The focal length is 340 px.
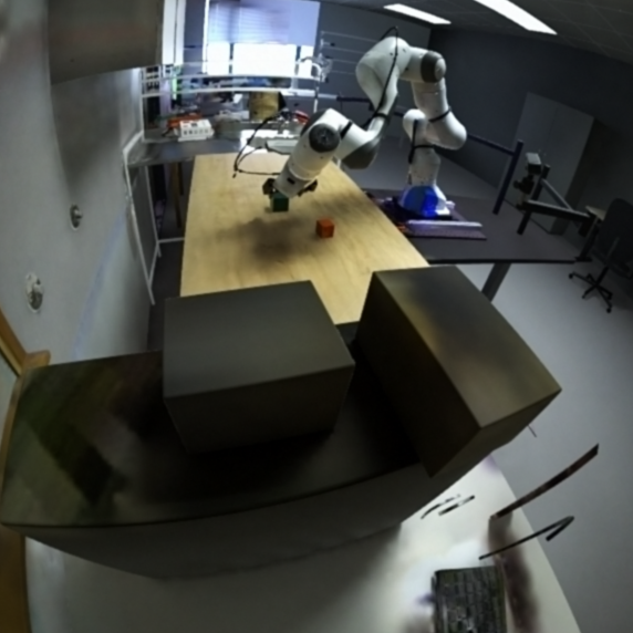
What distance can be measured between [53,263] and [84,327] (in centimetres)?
24.8

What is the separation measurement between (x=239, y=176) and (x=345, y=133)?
670 mm

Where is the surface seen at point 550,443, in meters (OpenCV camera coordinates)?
(1.330, 0.709, 1.486)

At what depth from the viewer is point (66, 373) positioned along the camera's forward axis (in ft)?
0.76

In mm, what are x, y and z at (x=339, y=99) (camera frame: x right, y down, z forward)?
(123, -1145, 1512)

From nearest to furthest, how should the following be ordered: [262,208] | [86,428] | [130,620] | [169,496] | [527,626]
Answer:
[169,496] → [86,428] → [130,620] → [527,626] → [262,208]

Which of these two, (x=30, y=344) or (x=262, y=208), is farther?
(x=262, y=208)

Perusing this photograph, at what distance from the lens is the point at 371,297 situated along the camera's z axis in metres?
0.26

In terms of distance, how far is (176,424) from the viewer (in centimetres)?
17.4

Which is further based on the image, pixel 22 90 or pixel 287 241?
pixel 287 241

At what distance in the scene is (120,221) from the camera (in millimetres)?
1327

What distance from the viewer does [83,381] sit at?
0.755 feet

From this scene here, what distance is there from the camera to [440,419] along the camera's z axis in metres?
0.19

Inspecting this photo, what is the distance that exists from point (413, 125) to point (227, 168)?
0.77m

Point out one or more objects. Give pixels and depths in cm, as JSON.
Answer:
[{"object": "wall cabinet door", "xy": [163, 7], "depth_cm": 49.9}, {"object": "dark carton", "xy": [280, 348], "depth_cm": 18.9}]

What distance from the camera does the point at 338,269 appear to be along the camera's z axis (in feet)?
2.69

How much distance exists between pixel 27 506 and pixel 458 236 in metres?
1.41

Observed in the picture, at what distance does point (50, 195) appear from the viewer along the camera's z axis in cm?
61.7
